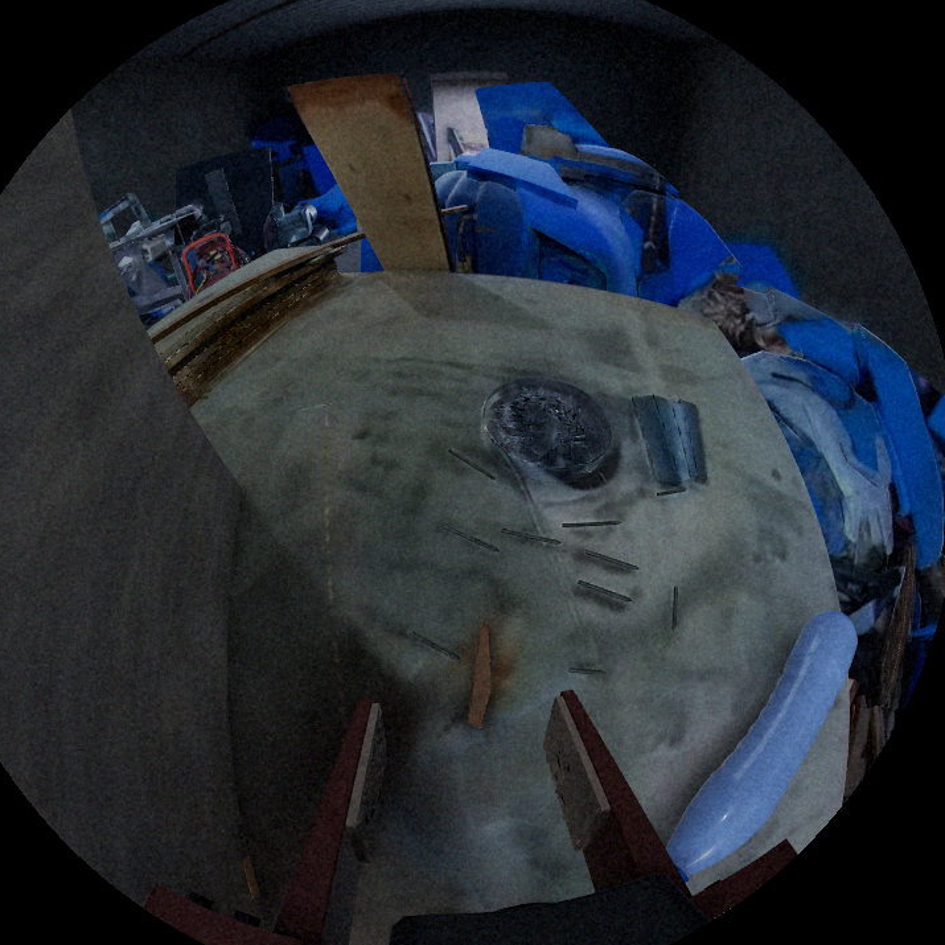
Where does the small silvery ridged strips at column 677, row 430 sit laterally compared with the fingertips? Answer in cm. 23.9 right
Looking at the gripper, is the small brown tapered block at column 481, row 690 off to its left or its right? right
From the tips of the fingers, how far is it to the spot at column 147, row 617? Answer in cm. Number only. 17.4
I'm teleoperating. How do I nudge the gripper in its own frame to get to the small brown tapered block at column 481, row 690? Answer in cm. 1.8 right, 7.1 down, 9.5 forward
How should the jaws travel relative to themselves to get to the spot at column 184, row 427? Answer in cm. 19.3 left, 8.6 up, 14.7 forward
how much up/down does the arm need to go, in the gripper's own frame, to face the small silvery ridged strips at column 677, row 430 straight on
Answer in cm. 8.5 up
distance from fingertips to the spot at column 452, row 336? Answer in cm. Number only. 44.6
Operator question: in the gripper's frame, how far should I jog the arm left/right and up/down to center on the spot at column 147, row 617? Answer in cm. 16.5 left, 1.4 down
